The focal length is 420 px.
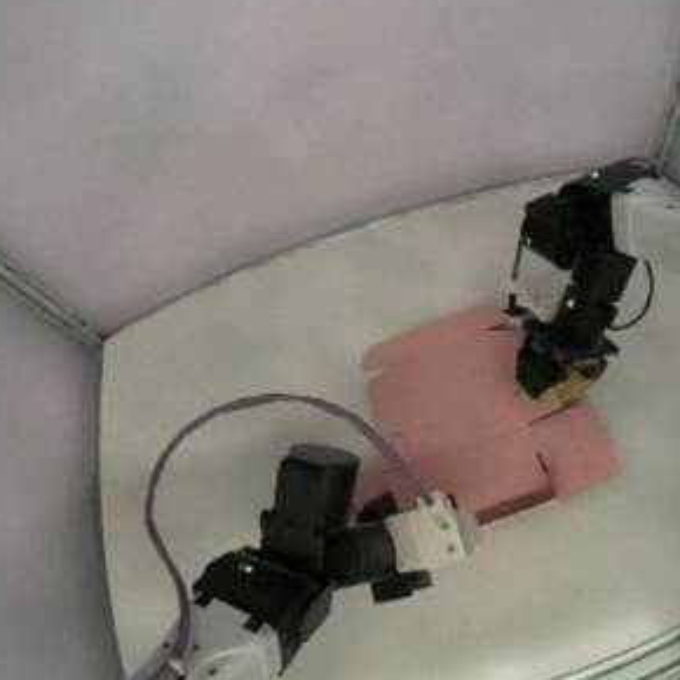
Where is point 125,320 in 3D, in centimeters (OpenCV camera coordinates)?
(-44.0, -5.6, 80.4)

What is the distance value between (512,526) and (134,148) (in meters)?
0.697

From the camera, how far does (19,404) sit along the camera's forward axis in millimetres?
559

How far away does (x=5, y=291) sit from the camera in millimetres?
594

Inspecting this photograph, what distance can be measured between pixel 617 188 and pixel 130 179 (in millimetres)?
607

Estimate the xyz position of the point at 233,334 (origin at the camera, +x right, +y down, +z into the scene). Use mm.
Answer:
(-172, -13, 675)

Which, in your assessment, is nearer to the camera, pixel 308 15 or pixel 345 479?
pixel 345 479

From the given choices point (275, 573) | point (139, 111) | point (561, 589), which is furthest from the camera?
point (139, 111)

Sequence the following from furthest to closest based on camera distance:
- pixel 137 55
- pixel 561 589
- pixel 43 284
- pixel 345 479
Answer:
pixel 43 284 > pixel 137 55 > pixel 561 589 > pixel 345 479

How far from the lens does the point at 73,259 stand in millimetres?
639

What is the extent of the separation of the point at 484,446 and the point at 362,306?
0.273 metres

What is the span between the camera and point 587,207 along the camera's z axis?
0.950 feet

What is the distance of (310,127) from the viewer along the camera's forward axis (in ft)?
1.860

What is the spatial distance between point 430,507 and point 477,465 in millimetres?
178

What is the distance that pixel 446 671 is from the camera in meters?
0.359

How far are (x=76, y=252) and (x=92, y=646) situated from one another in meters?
0.643

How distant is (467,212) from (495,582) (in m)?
0.558

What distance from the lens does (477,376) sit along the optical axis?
508 millimetres

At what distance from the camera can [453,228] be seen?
0.656m

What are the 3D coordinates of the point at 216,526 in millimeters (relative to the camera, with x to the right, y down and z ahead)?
(-174, 247, 525)

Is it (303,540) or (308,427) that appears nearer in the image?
(303,540)

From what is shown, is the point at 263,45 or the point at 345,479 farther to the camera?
the point at 263,45

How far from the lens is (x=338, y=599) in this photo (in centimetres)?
43.6
